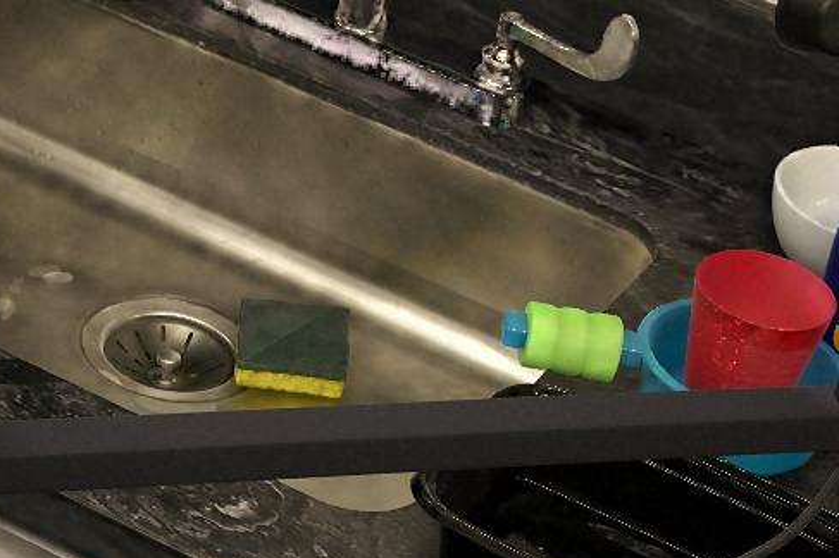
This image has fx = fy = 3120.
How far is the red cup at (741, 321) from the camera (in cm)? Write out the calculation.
True size ~ 7.3 cm
Edge pixels: (691, 316), (824, 331)
Size in the image = sqrt((824 - 691)**2 + (331 - 316)**2) = 134 px
Depth = focal length * true size / size in the image = 3120 * 7.3 / 134 = 170.0 cm
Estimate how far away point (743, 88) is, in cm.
198.5
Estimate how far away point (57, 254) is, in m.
2.051
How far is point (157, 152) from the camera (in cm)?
208.6
